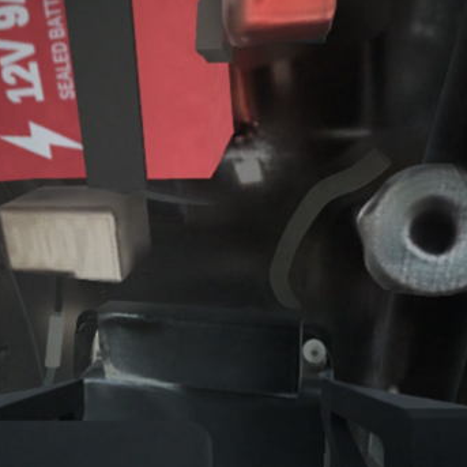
hand lined up w/ the spot at pixel <253, 422> to within 1.9 cm? True or false? Answer: false
How far are the tips of the gripper jaws from the spot at pixel <357, 341> (centimeters)? Answer: It's 10.6 cm.
How far should the hand move laterally to line up with the spot at pixel <271, 57> (centimeters)? Answer: Looks like 2.5 cm to the right.
What is the depth gap between the gripper fingertips and the spot at pixel <271, 57>, along the approach direction only (centimeters)? Answer: 0.5 cm or so.
camera view, up or down, to get the fingers pointed at the spot at pixel <271, 57> Answer: In the picture, up.
In gripper-forward terms, how far away is the spot at pixel <253, 422> from the tips (centimeters)? Answer: Roughly 2.6 cm.
